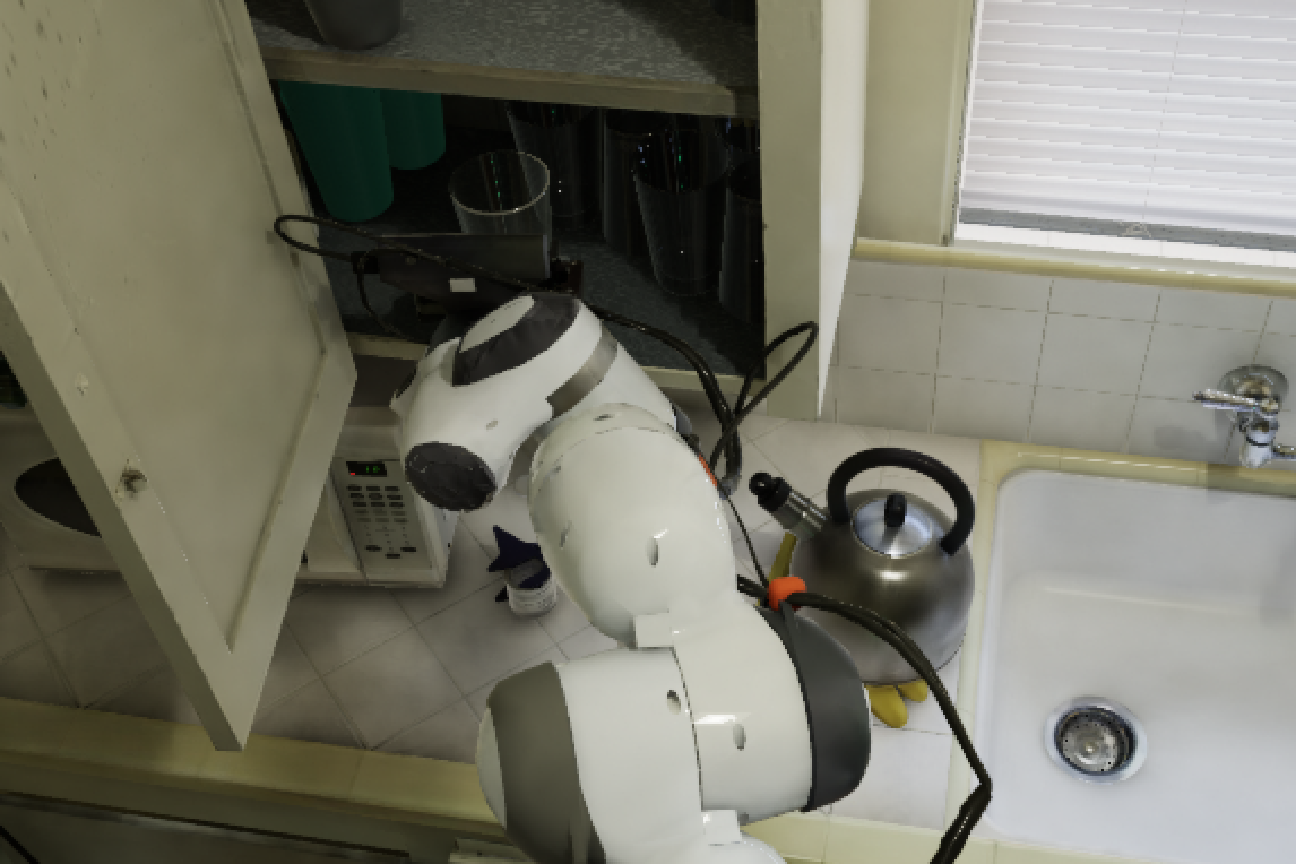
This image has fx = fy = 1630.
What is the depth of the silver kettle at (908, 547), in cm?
163.9
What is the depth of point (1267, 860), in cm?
170.7
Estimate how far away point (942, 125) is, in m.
1.559
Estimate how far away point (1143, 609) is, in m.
1.911
